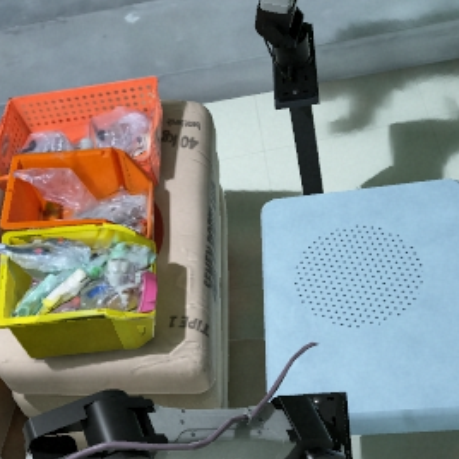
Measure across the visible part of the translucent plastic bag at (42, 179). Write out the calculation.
Real size ≈ 15.0 cm
Edge pixels: (13, 169), (95, 197)
Size in pixels = sqrt((95 - 13)^2 + (197 - 169)^2) = 87 px
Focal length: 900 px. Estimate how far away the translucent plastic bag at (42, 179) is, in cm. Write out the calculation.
Depth = focal length * real size / size in pixels = 900 * 15.0 / 87 = 155.2 cm
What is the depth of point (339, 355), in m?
1.443
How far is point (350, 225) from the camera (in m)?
1.589
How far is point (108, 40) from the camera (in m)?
2.487
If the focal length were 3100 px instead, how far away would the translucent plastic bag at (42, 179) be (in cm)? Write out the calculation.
Depth = focal length * real size / size in pixels = 3100 * 15.0 / 87 = 534.5 cm
